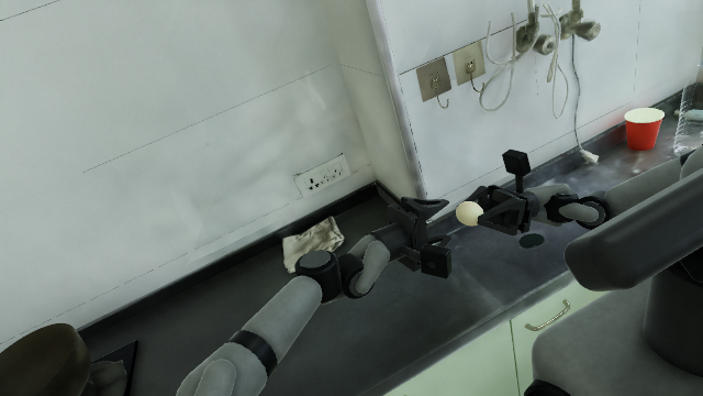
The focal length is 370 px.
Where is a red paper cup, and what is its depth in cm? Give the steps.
Pixel: (639, 128)
Edge pixels: (644, 107), (644, 150)
Span in the image = 150 - 107 = 43 px
Physical span ≈ 10.7 cm
Distance from the camera = focal length * physical span / span in the image = 370 * 10.7 / 43 = 92.1 cm
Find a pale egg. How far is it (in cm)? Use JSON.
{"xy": [470, 211], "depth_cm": 65.8}
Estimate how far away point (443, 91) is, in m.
0.744
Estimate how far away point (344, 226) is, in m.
1.052
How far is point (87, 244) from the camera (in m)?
0.905
